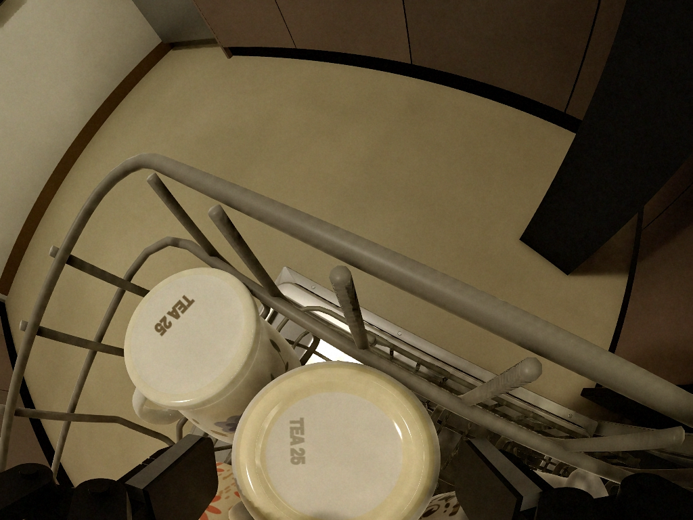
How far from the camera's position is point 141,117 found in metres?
1.261

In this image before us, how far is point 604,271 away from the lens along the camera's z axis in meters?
0.567

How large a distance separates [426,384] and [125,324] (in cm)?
104.2

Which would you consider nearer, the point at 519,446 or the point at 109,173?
the point at 109,173

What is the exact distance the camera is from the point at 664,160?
23.2 centimetres

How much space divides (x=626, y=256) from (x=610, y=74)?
547 millimetres

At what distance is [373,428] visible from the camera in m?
0.075

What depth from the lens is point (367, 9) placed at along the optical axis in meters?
0.701

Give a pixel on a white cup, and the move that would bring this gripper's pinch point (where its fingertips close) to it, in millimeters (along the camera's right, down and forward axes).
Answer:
[198,364], offset (-44, -31, 8)

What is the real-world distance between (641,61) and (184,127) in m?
1.363

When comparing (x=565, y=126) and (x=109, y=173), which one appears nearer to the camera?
(x=109, y=173)

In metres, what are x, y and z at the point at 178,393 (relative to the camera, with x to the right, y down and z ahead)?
(-0.053, 0.042, 0.085)

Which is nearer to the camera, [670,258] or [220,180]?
[220,180]

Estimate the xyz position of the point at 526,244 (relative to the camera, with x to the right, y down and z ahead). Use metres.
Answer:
(0.401, -0.035, 0.633)

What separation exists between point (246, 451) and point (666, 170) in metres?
0.476

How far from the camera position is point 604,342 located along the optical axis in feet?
1.695

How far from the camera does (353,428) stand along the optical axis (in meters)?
0.076

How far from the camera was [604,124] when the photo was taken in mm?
277

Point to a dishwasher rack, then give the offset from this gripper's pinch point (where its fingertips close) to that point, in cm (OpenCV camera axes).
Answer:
(647, 388), offset (5.4, -4.2, -4.9)
